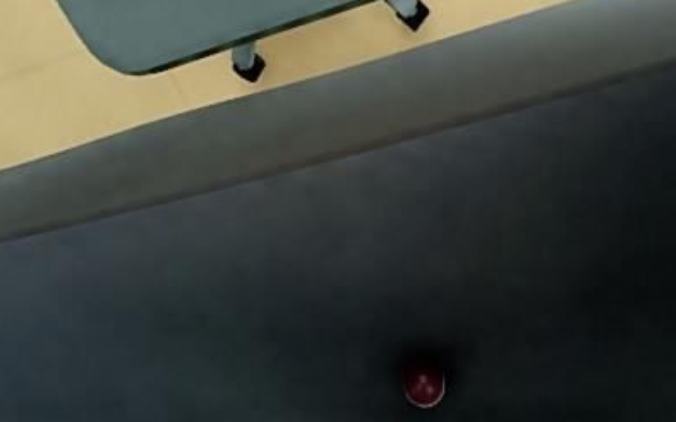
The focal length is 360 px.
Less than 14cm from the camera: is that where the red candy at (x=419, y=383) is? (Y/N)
Y
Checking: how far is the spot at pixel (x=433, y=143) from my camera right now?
The image puts the spot at pixel (x=433, y=143) at a depth of 7.8cm.
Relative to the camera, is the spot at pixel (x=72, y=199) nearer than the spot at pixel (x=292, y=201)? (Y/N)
N
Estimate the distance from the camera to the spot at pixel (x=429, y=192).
Judging by eye, the spot at pixel (x=429, y=192) is 8.2cm from the camera.
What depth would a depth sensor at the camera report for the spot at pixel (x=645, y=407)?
The depth of the spot at pixel (x=645, y=407) is 10.8cm.
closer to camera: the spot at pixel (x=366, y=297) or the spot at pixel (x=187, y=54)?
Of the two, the spot at pixel (x=366, y=297) and the spot at pixel (x=187, y=54), the one nearest the camera is the spot at pixel (x=366, y=297).
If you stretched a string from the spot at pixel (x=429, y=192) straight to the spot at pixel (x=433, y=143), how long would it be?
A straight line from the spot at pixel (x=429, y=192) to the spot at pixel (x=433, y=143) would be 1.2cm long.
